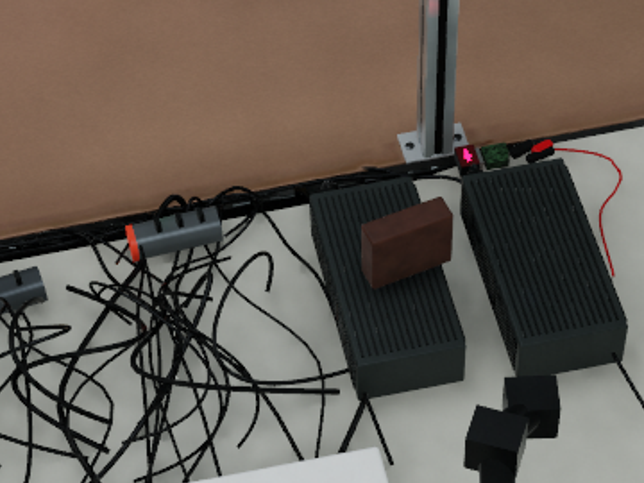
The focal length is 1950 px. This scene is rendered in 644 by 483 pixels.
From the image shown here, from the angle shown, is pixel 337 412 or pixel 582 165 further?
pixel 582 165

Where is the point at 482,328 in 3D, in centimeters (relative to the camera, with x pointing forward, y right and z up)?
(237.6, 19.4, -10.5)

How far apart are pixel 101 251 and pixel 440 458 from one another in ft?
1.717

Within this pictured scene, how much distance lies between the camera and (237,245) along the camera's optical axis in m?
2.465

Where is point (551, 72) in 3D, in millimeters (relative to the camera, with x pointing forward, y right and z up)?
(2630, 307, 226)

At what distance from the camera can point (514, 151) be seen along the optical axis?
253.7 cm

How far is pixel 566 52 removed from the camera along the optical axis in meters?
2.652

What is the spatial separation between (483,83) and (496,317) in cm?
39.4

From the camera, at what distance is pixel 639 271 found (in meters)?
2.425

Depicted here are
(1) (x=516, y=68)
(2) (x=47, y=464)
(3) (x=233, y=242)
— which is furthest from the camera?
(1) (x=516, y=68)

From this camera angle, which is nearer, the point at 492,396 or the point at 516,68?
the point at 492,396

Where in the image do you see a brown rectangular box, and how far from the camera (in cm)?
(414, 253), 230.0 cm

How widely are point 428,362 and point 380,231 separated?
0.535 feet

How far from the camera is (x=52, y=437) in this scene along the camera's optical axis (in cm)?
229.1

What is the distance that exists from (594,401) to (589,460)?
0.083 metres

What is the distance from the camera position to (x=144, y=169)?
2542 millimetres

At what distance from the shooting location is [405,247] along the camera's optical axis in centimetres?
228.5

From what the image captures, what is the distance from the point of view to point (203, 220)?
2.443m
